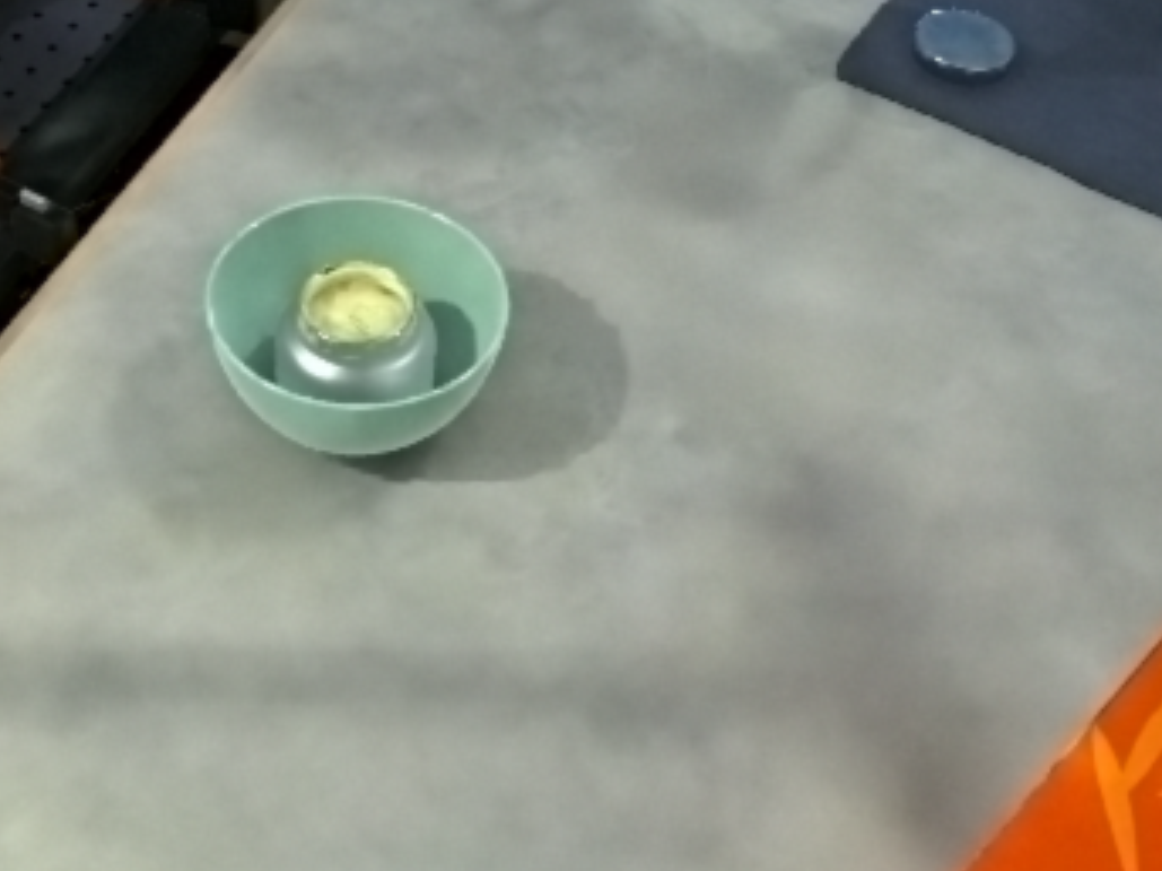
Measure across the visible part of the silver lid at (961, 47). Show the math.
Real span: about 6.7 cm
Edges: (911, 47), (1016, 47)
Span in the image = 1016 - 911 = 105 px
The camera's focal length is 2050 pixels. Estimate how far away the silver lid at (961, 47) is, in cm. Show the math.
Distance from the camera = focal length * real span / span in the image = 2050 * 6.7 / 105 = 130.8 cm
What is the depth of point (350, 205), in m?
1.071
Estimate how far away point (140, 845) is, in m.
0.875
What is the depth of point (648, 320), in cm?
112.0
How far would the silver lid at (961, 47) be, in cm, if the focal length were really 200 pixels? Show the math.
Distance from the camera = focal length * real span / span in the image = 200 * 6.7 / 105 = 12.8 cm
